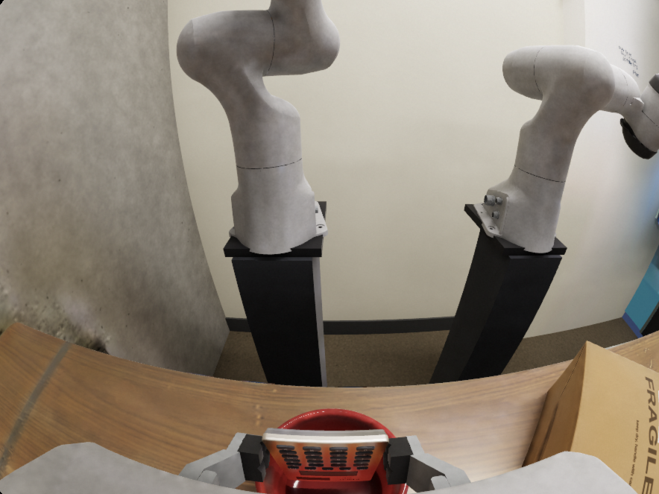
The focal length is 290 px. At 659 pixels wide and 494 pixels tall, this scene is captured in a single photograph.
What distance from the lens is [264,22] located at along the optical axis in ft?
0.975

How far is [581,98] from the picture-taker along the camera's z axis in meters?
0.268

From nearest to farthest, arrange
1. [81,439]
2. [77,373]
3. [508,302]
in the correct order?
[81,439] → [77,373] → [508,302]

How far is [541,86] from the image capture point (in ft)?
1.094

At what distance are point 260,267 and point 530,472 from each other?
18.10 inches

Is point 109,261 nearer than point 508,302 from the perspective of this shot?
No

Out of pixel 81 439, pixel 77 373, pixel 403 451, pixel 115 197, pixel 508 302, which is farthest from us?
pixel 115 197

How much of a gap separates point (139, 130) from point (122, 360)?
0.731m

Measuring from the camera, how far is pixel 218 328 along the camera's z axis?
1308 mm

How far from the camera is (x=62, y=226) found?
0.448 m

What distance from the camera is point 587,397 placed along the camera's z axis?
0.432ft

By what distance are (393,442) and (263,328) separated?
0.489m

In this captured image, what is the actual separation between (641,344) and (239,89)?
706 millimetres

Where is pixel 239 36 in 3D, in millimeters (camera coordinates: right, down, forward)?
(-118, -272, 289)

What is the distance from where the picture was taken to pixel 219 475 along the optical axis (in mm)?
83

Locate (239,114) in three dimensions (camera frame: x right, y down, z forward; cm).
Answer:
(-12.8, -18.7, 36.2)

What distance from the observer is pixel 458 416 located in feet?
0.729

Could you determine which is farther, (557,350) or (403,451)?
(557,350)

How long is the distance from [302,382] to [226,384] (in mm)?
441

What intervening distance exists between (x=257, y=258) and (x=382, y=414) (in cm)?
32.4

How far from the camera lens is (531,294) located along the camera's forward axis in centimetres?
49.7

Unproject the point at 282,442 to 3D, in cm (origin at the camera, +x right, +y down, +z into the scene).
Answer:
(-2.1, 8.4, 10.2)

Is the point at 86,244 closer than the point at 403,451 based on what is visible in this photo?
No
